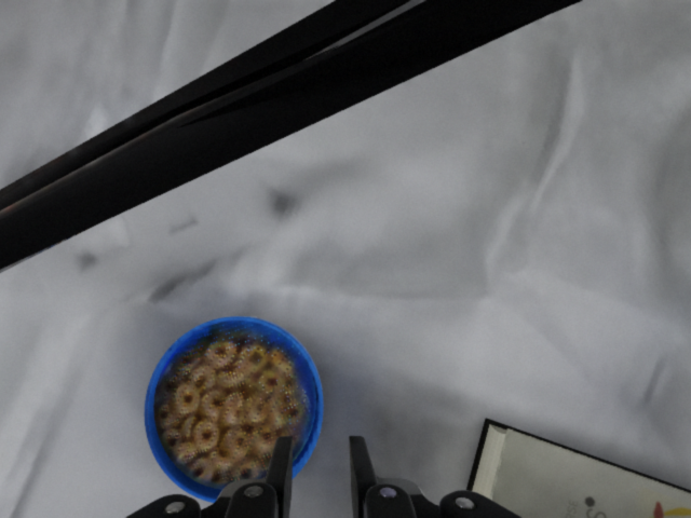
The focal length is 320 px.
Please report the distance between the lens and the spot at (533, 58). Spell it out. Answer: two hundred fifty-two millimetres
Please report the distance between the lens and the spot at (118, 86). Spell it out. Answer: two hundred thirty-two millimetres
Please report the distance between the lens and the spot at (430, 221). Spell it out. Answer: two hundred thirty-four millimetres
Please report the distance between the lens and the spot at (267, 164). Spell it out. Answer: two hundred thirty-two millimetres
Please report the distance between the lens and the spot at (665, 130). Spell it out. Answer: two hundred forty-four millimetres
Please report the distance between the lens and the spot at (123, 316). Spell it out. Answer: two hundred twelve millimetres
